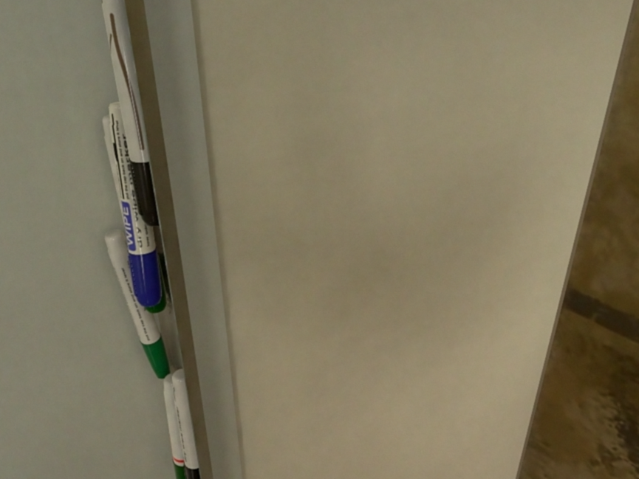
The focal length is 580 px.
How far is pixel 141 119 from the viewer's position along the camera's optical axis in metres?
0.338

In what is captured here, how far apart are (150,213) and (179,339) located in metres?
0.100

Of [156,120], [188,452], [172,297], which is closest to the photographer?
[156,120]

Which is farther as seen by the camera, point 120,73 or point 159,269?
point 159,269

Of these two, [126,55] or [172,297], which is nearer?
[126,55]

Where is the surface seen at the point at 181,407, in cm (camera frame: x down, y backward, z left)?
(13.1, -45.1, 10.7)

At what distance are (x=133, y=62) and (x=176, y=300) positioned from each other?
16.1cm

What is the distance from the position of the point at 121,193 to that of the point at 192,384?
158 mm

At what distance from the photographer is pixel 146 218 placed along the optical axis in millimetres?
368

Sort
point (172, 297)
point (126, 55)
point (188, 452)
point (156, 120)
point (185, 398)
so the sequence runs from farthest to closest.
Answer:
point (188, 452) > point (185, 398) > point (172, 297) > point (156, 120) > point (126, 55)

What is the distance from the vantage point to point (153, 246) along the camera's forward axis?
393 millimetres

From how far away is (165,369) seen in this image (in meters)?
0.474

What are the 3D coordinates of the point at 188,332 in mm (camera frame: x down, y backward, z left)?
(68, -423, 95)

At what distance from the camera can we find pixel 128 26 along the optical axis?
30.8 centimetres

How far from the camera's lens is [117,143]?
14.21 inches

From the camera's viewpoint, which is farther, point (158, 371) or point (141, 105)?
point (158, 371)

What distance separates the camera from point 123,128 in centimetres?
35.7

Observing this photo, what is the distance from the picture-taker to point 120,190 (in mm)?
374

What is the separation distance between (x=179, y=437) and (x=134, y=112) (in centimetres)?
28.7

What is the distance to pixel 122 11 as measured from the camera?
311 mm

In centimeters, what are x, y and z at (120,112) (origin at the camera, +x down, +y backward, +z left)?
(-7.7, -35.4, 12.1)

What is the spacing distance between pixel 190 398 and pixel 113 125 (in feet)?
0.695

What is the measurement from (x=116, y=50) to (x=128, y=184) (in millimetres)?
86
